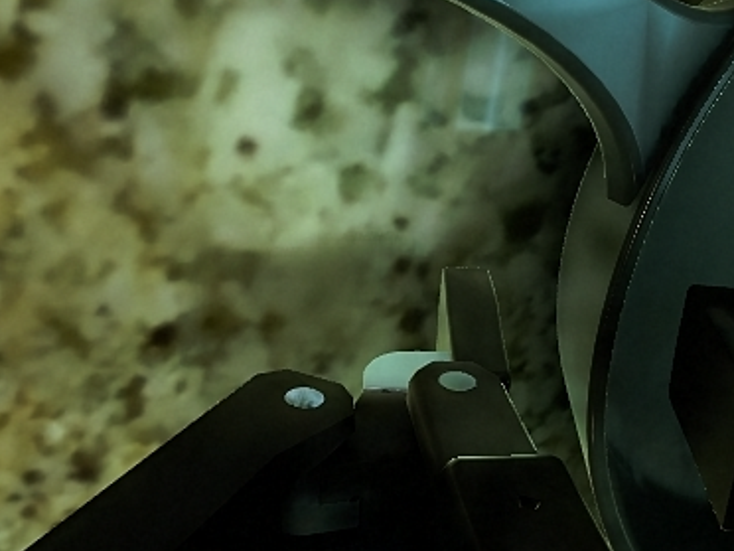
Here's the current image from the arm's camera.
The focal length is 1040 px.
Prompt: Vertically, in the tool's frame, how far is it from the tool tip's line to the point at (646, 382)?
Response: down 2.8 cm

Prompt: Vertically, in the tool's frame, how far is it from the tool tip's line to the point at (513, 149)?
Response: up 2.5 cm

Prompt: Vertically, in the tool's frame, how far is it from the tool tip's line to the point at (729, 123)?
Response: up 2.5 cm

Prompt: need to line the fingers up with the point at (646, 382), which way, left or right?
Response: right

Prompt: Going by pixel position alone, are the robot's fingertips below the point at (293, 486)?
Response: no

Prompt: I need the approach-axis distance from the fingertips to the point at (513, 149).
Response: 2.2 cm

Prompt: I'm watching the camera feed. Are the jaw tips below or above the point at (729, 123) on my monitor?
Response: below

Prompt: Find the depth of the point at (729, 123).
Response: 19.8 cm

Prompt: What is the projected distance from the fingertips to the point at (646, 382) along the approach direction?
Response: 3.4 cm

